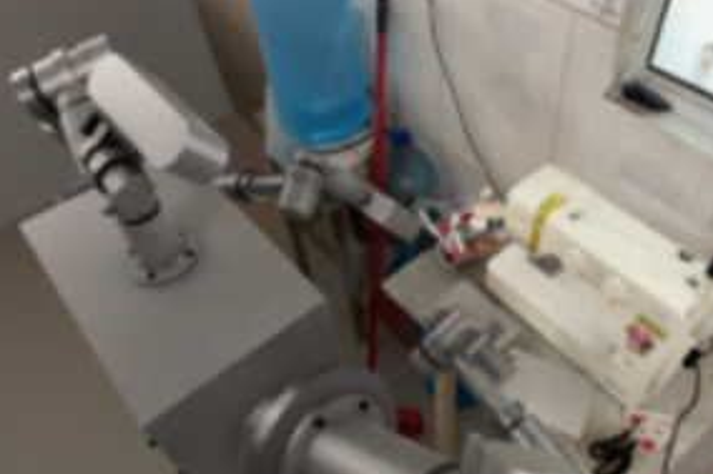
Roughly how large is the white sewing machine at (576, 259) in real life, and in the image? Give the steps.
Real span ≈ 36.5 cm
Endpoints: (507, 204), (690, 349)
Span in pixels = sqrt((690 - 507)^2 + (349 - 204)^2) = 233 px
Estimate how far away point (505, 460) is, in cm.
39.5
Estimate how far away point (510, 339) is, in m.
1.13
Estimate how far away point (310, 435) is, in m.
0.50
